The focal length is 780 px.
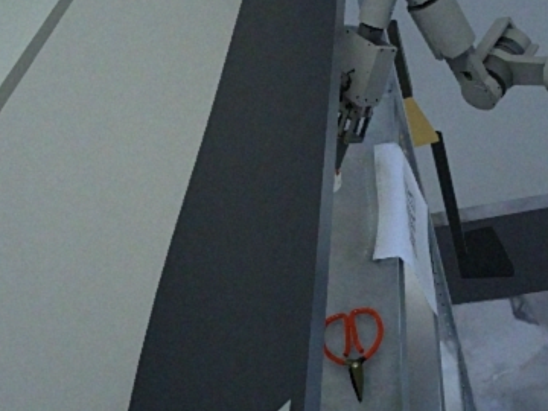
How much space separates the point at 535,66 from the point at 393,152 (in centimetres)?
29.2

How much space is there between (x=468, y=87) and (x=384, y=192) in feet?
0.722

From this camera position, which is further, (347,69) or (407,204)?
(407,204)

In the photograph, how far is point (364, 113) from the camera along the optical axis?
1174 mm

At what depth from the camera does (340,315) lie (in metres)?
1.116

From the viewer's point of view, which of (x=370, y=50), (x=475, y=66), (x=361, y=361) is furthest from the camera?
(x=475, y=66)

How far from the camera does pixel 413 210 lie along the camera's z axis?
1.347 metres

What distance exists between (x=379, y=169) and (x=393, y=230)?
0.163 metres

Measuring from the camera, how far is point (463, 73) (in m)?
1.223

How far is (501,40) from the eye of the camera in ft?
4.119

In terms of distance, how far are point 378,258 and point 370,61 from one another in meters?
0.297

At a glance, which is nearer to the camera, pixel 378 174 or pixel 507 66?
pixel 507 66

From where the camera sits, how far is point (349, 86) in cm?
115.6

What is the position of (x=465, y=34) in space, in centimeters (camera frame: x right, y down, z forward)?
(29.1, -26.0, 116.0)

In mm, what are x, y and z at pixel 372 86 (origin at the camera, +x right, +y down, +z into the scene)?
(146, -176, 1137)

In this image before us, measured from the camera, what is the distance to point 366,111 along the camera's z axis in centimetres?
117.3

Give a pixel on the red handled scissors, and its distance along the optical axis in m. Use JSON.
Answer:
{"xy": [358, 387], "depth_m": 1.013}

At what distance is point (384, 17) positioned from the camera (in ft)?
3.634
